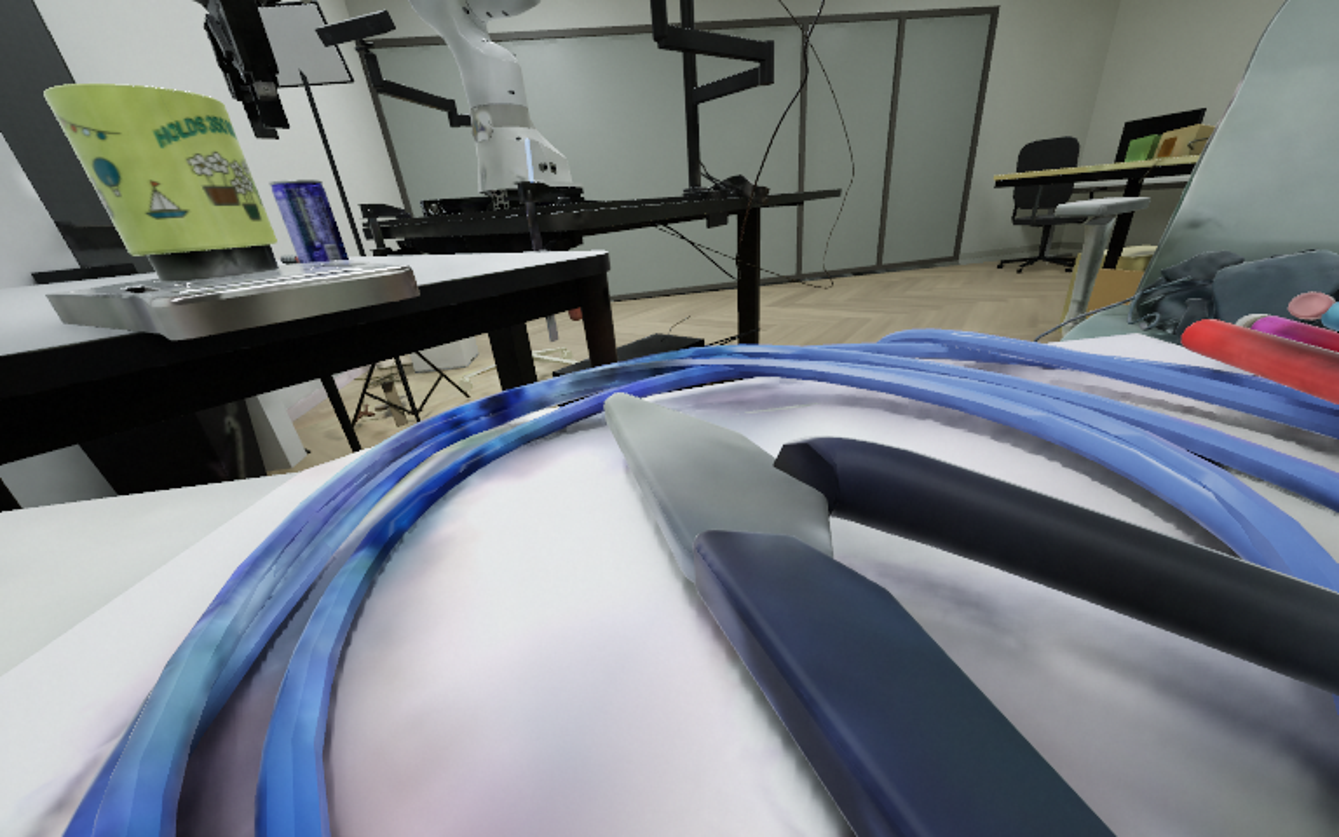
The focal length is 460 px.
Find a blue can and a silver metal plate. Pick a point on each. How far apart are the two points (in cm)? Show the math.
Blue can: pixel (299, 213), depth: about 53.8 cm
Silver metal plate: pixel (152, 300), depth: about 22.5 cm
Gap in the image plane: about 25.6 cm
Depth gap = 53.8 - 22.5 = 31.3 cm
Total distance = sqrt(gap in the image plane^2 + depth gap^2) = sqrt(25.6^2 + 31.3^2) = 40.4 cm
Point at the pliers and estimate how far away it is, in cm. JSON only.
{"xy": [926, 740], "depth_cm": 4.1}
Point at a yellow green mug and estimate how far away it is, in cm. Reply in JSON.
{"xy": [173, 178], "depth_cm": 30.3}
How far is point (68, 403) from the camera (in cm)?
27.0
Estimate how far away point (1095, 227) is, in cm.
96.8
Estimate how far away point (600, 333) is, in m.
0.579
